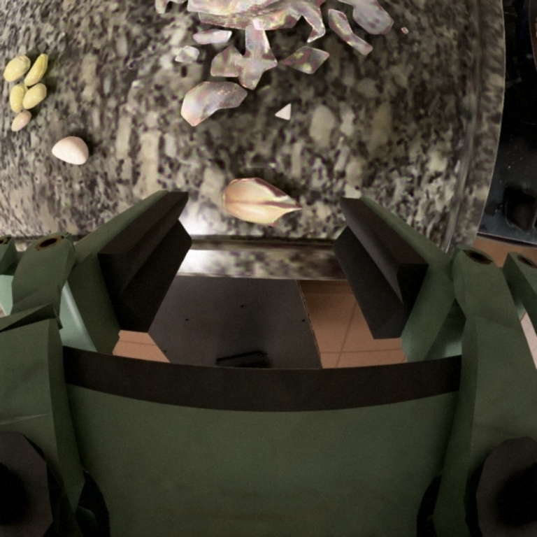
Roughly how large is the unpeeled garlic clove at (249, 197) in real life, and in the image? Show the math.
Actual size ≈ 3.0 cm
Edge pixels: (226, 186), (283, 215)
Apparent size = √((283 − 226)² + (215 − 186)²) = 64 px
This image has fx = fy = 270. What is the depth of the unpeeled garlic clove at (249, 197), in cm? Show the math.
Distance = focal length × actual size / apparent size = 270 × 3.0 / 64 = 12.7 cm
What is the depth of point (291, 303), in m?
0.772
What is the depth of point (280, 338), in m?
0.844
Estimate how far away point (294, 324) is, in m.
0.813
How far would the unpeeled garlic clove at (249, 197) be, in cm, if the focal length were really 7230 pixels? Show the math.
Distance = focal length × actual size / apparent size = 7230 × 3.0 / 64 = 338.9 cm
